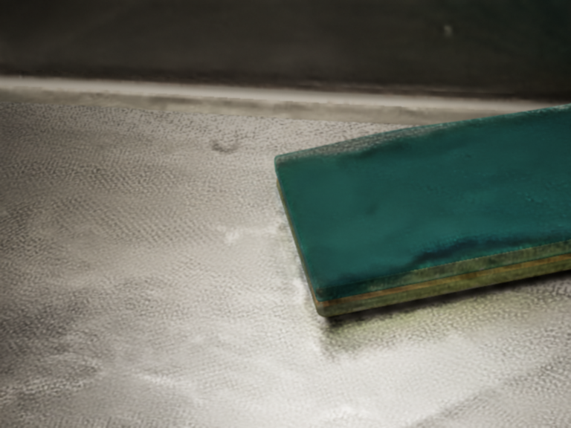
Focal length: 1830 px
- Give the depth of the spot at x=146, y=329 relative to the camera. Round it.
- 57 cm
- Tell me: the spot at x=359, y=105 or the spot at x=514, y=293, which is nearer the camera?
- the spot at x=514, y=293
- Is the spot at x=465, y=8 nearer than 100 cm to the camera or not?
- yes
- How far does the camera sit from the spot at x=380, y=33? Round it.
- 64 cm
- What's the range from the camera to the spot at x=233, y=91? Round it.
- 67 cm
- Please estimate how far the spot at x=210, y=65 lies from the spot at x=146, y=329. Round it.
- 14 cm
